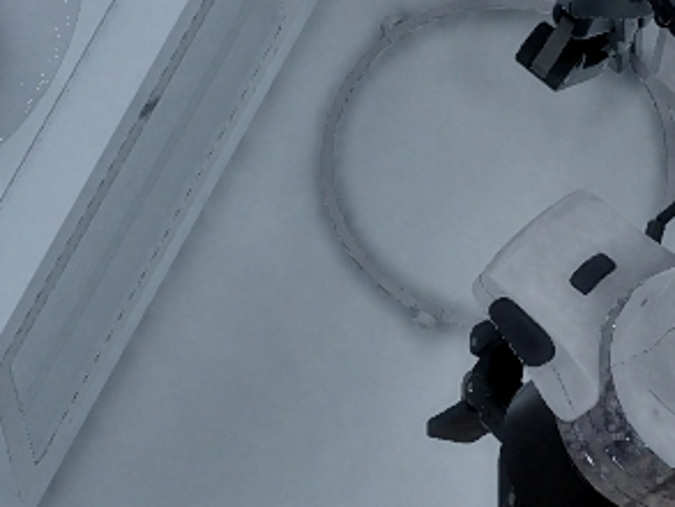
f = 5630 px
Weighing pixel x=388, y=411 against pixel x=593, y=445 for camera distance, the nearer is pixel x=593, y=445.
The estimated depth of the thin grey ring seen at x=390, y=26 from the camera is 9.3ft.
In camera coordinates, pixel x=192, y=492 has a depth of 9.0ft.
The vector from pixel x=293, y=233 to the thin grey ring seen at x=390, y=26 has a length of 0.4ft.
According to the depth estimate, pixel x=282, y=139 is 9.3ft from the camera.
